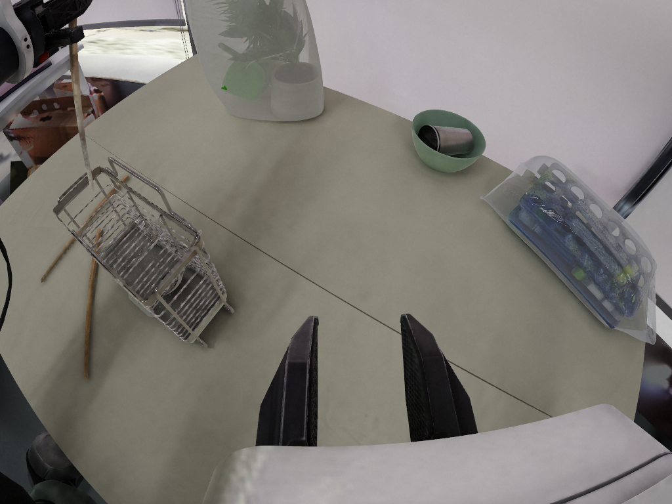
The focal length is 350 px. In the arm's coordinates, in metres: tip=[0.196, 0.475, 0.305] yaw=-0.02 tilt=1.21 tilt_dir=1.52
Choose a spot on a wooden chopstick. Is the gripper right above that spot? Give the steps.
Wooden chopstick: pixel (78, 109)
Spot straight below the gripper: (328, 404)
Gap right in the picture: about -0.263 m
Gap up in the picture: about 0.214 m
Picture right, in the arm's axes = (cos(yaw), sin(yaw)) = (cos(-0.02), sin(-0.02)) = (1.000, -0.020)
Picture up, in the arm's axes = (-sin(yaw), cos(yaw)) = (0.020, 1.000)
Move = gap right * picture right + gap up * picture up = -0.263 * (1.000, -0.020) + 0.214 * (0.020, 1.000) = (-0.259, 0.219) m
Goal = tip + move = (0.196, 0.475) + (-0.259, 0.219) = (-0.063, 0.694) m
Length of the move = sqrt((-0.259)^2 + 0.219^2) = 0.339 m
Lined up (within 0.02 m)? 0.339 >= 0.02, so no
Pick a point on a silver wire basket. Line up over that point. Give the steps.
Silver wire basket: pixel (135, 245)
Spot straight below the gripper: (328, 404)
Gap right in the picture: about -0.277 m
Gap up in the picture: about 0.192 m
Picture right, in the arm's axes = (cos(yaw), sin(yaw)) = (cos(-0.02), sin(-0.02)) = (1.000, -0.020)
Picture up, in the arm's axes = (-sin(yaw), cos(yaw)) = (0.020, 1.000)
Move = gap right * picture right + gap up * picture up = -0.277 * (1.000, -0.020) + 0.192 * (0.020, 1.000) = (-0.273, 0.198) m
Goal = tip + move = (0.196, 0.475) + (-0.273, 0.198) = (-0.077, 0.673) m
Length of the move = sqrt((-0.273)^2 + 0.198^2) = 0.337 m
Lined up to begin with (within 0.02 m)? 0.337 >= 0.02, so no
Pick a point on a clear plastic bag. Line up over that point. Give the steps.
Clear plastic bag: pixel (544, 185)
Spot straight below the gripper: (328, 404)
Gap right in the picture: about 0.310 m
Gap up in the picture: about 0.267 m
Picture right, in the arm's axes = (cos(yaw), sin(yaw)) = (cos(-0.02), sin(-0.02)) = (1.000, -0.020)
Picture up, in the arm's axes = (-sin(yaw), cos(yaw)) = (0.020, 1.000)
Move = gap right * picture right + gap up * picture up = 0.310 * (1.000, -0.020) + 0.267 * (0.020, 1.000) = (0.315, 0.261) m
Goal = tip + move = (0.196, 0.475) + (0.315, 0.261) = (0.511, 0.736) m
Length of the move = sqrt(0.315^2 + 0.261^2) = 0.409 m
Lined up to begin with (within 0.02 m)? 0.409 >= 0.02, so no
